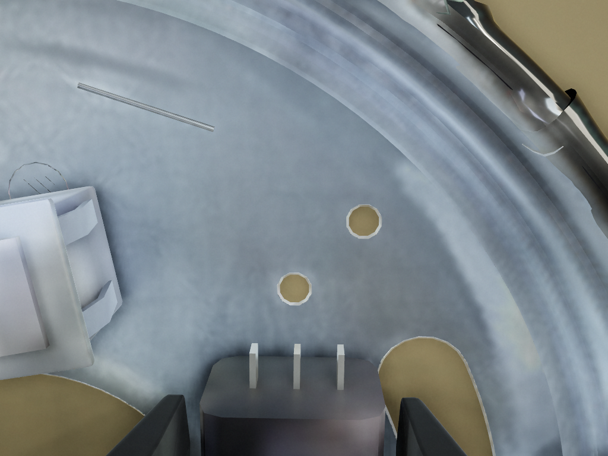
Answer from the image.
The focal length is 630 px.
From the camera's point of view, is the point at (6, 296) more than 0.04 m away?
yep
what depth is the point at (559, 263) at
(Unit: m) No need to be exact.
0.10 m
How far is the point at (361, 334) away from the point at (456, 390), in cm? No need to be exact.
2 cm
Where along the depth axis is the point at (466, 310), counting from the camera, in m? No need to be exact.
0.11 m
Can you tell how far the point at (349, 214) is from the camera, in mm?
107 mm
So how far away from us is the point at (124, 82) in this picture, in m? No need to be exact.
0.10 m
